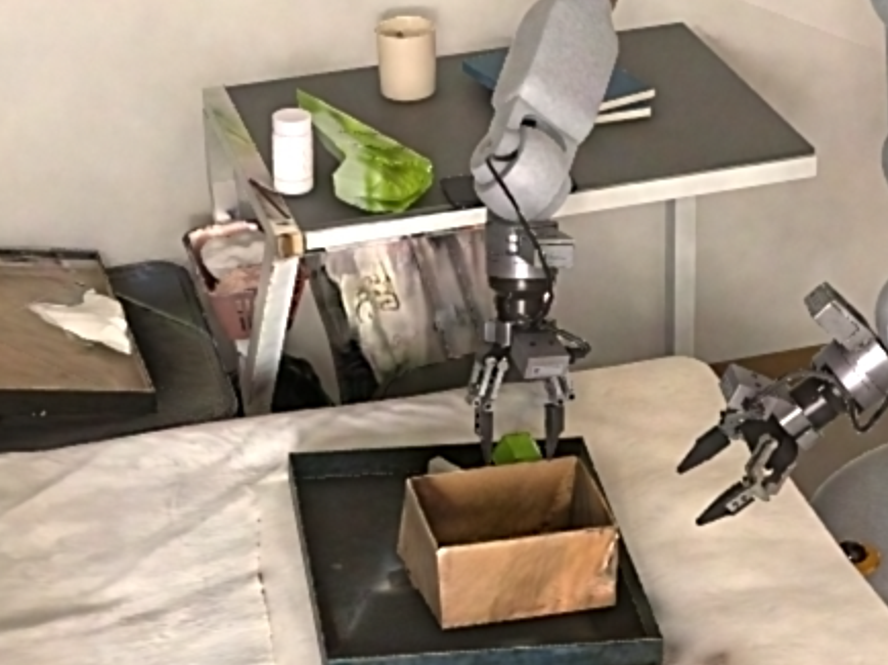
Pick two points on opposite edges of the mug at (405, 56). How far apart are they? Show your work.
True size ≈ 11.4 cm
Opposite edges: (405, 16), (405, 100)
Size in pixels = 100 - 16 = 84 px
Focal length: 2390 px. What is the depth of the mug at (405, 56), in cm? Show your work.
Distance = focal length · true size / size in pixels = 2390 · 11.4 / 84 = 324.4 cm
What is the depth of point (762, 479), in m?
2.261
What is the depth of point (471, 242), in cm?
310.7
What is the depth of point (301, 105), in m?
2.916
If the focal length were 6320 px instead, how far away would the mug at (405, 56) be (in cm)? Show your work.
Distance = focal length · true size / size in pixels = 6320 · 11.4 / 84 = 857.7 cm
